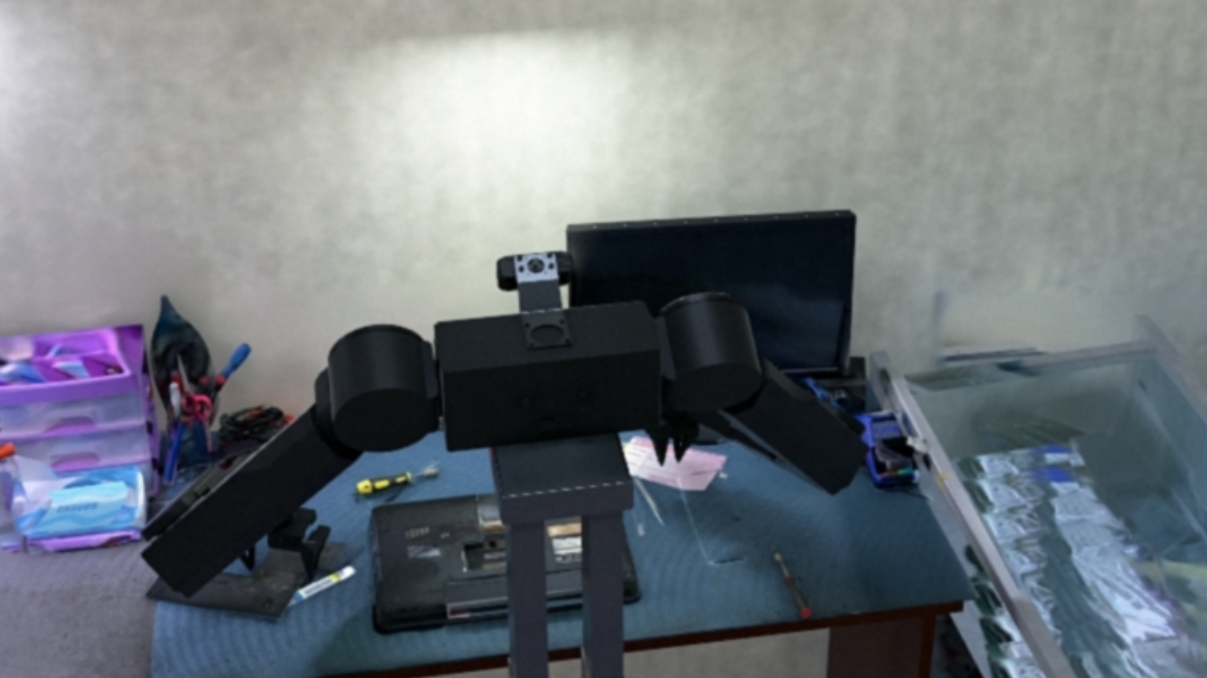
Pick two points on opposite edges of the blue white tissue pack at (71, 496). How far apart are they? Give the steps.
True size ≈ 19.0 cm
Edge pixels: (13, 494), (144, 499)
Size in the image = sqrt((144 - 13)^2 + (499 - 494)^2) = 131 px
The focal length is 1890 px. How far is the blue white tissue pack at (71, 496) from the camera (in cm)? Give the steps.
Depth = focal length * true size / size in the image = 1890 * 19.0 / 131 = 274.1 cm
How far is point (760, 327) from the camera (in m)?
3.091
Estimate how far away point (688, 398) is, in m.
2.329
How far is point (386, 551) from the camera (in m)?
2.802
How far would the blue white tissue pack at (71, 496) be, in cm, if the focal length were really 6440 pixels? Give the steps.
Depth = focal length * true size / size in the image = 6440 * 19.0 / 131 = 934.0 cm
